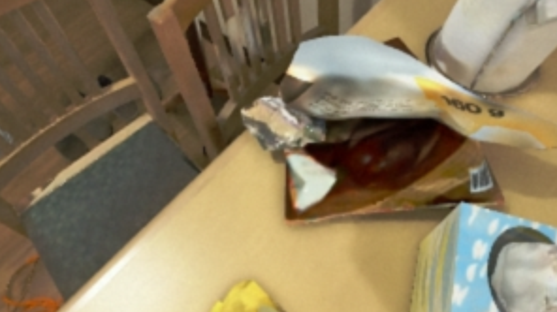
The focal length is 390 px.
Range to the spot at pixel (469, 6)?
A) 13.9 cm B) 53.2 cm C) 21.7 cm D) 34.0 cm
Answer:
B
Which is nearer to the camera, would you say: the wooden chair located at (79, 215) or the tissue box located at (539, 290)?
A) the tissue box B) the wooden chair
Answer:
A
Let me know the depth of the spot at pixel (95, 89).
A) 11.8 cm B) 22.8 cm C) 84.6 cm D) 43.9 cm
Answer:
C
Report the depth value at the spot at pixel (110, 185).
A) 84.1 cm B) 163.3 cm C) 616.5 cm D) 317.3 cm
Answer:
A
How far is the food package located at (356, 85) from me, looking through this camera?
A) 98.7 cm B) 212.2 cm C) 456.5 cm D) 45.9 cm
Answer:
D
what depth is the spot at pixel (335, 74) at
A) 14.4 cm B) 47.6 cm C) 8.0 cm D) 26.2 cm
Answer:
B
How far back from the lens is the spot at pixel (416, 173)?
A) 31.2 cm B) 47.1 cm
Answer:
B
